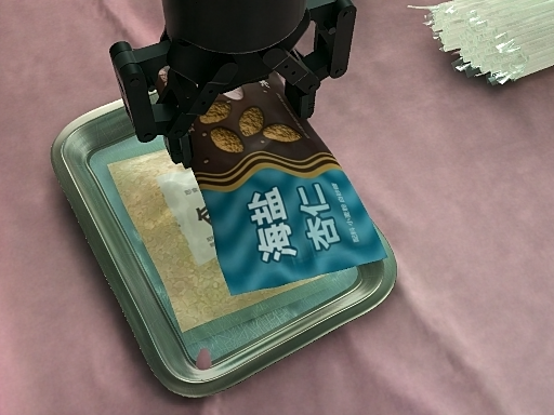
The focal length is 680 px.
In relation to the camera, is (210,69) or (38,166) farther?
(38,166)

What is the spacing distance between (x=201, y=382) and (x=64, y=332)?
109 millimetres

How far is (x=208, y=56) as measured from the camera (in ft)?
1.19

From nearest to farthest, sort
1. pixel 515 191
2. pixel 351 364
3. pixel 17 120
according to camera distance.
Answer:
pixel 351 364
pixel 515 191
pixel 17 120

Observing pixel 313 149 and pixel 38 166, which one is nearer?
pixel 313 149

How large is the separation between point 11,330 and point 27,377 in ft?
0.12

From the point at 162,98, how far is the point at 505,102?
1.048 feet

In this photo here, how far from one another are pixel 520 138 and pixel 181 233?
290 mm

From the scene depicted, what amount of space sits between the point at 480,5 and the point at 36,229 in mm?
405

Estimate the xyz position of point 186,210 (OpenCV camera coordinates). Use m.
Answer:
(-0.066, 0.002, 0.494)

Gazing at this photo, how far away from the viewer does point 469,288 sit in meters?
0.49

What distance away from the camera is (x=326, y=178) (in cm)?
41.8

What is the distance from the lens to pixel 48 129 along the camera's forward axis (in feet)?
1.85

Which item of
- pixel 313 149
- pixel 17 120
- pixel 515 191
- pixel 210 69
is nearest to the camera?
pixel 210 69

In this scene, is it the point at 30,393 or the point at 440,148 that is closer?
the point at 30,393

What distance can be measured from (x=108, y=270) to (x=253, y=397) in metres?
0.13

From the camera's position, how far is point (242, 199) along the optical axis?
407 mm

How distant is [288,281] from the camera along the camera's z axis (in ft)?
1.29

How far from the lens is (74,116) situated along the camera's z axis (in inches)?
22.46

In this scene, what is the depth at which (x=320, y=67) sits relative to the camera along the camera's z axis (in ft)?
1.37

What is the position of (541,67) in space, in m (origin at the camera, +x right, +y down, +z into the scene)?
(0.222, -0.118, 0.568)

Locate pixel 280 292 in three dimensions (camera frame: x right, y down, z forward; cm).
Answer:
(0.3, 6.0, 47.5)

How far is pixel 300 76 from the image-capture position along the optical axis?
15.72 inches
